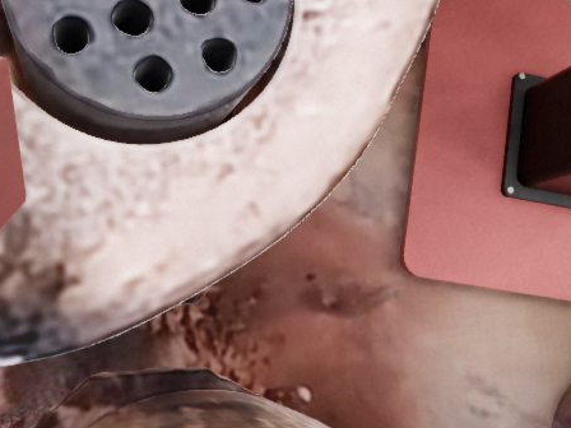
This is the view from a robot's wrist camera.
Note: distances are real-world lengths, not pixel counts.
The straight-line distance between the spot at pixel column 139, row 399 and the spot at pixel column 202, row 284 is 387 millimeters.
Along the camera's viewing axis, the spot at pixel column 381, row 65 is 275 millimeters out.
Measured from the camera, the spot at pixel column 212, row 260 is 255 millimeters away.
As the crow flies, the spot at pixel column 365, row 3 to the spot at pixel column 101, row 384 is 421 millimeters.
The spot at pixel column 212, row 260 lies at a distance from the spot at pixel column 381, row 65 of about 91 millimeters.
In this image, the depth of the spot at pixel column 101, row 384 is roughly 610 millimeters.
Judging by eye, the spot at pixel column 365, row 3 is 283 millimeters from the camera.
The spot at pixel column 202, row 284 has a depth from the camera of 253 millimeters.
